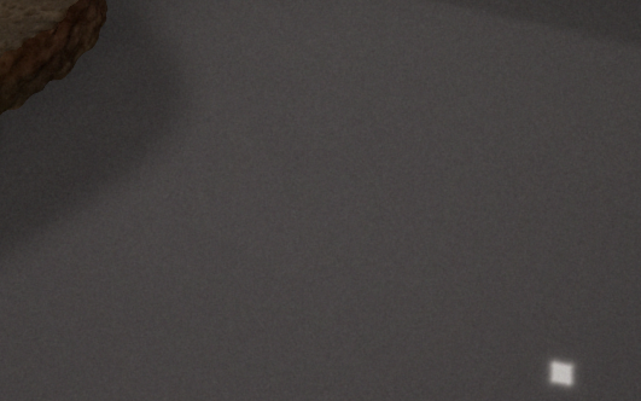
what is distance of the spot at <5, 17> to the camera
I need it in m. Number only.
0.190

What's the depth to the spot at <62, 53>, in m? Number only.
0.193

what depth is the spot at <17, 83> at
I need it in m. Number only.
0.187

At what distance from the camera does the spot at <52, 25> appear, in m? Number only.
0.188

In this image, is the spot at <29, 23> over 0.4 m away from the camera? Return a boolean.
False

Between the spot at <17, 83> and the spot at <52, 25>, what's the distance, in m? Number only.
0.014

Measure how far the spot at <36, 91> and the spot at <29, 23> are from each other. I need it in m. Number only.
0.014

